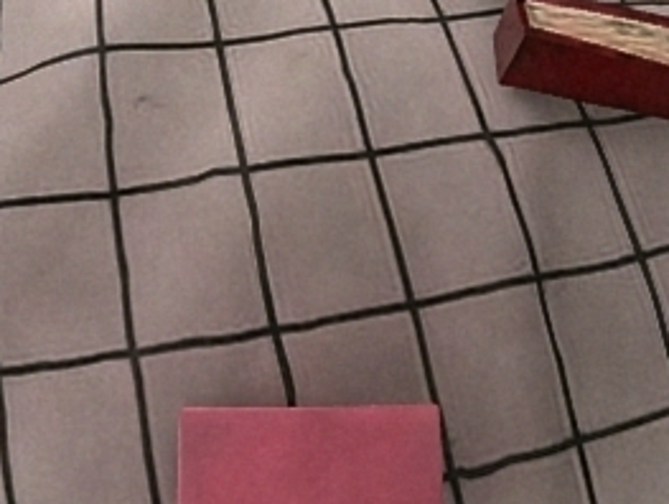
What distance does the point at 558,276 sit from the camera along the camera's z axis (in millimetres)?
202

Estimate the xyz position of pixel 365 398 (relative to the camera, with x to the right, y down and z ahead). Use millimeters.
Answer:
(8, 38, 185)

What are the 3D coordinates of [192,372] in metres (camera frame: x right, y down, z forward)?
(-0.037, 0.032, 0.180)

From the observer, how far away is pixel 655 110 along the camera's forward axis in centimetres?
22.4

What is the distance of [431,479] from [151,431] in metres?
0.08

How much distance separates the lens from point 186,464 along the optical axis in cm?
12.8

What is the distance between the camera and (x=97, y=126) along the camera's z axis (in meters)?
0.20

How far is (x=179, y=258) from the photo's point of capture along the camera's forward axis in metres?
0.19

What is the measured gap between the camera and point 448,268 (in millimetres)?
199

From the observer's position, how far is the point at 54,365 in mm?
178

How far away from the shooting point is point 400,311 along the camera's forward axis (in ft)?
0.64

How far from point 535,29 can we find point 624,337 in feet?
0.31

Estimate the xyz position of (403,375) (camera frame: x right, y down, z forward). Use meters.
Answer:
(0.019, 0.033, 0.189)

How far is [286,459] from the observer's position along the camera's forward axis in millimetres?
130
